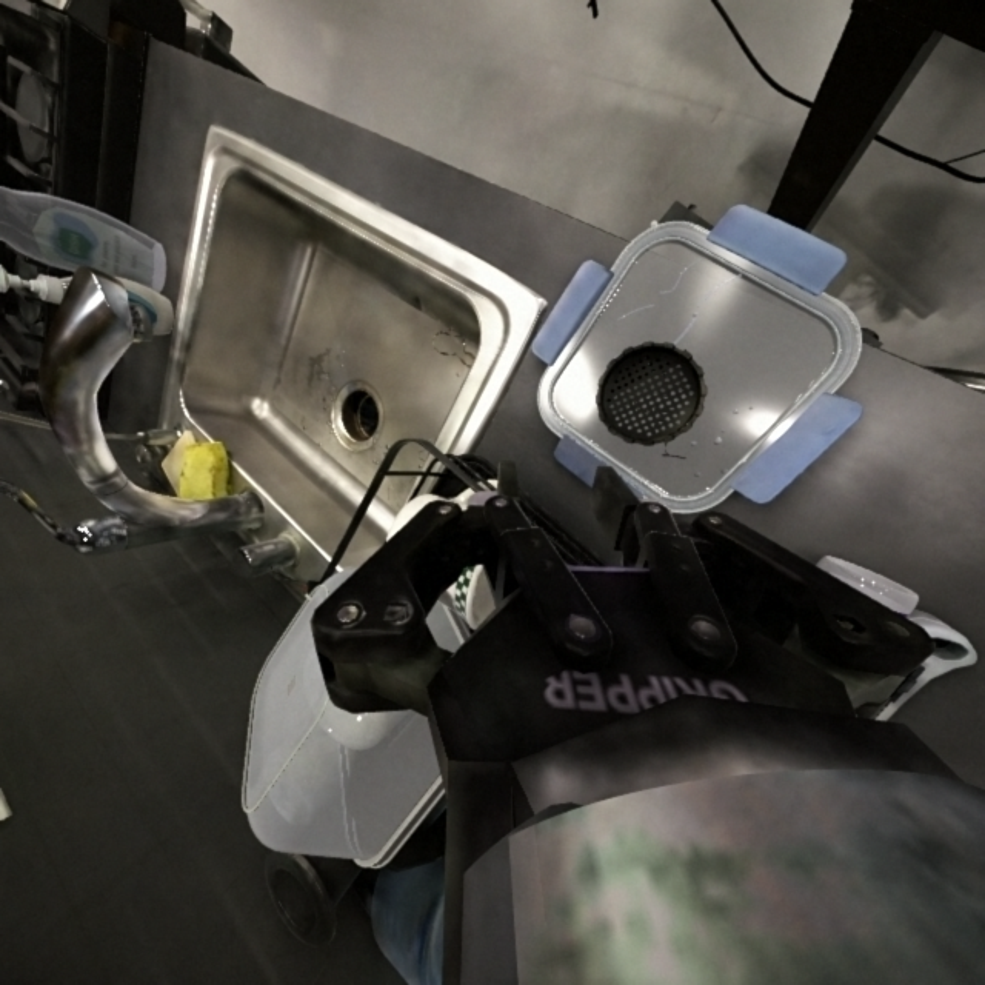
In the end effector frame, the vertical misalignment between the approach axis and pixel (939, 30) is 20.7 centimeters up.
In the end effector frame, the vertical misalignment between the approach axis and the black dish rack at pixel (362, 508) is 6.5 centimeters down.
In the end effector frame, the vertical misalignment between the approach axis and the sink strainer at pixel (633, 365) is 3.1 centimeters up.
In the end effector frame, the vertical misalignment between the approach axis and the faucet spout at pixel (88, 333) is 5.2 centimeters up.
In the end effector frame, the vertical misalignment between the approach axis and pixel (928, 19) is 21.2 centimeters up.
In the end effector frame, the vertical misalignment between the approach axis and pixel (798, 285) is 8.3 centimeters up.
Relative to the jaws, the side-to-side position of the black dish rack at pixel (362, 508) is 12.6 centimeters to the left.
The forward offset of the faucet spout from the gripper's fingertips along the tool axis is 16.0 centimeters.
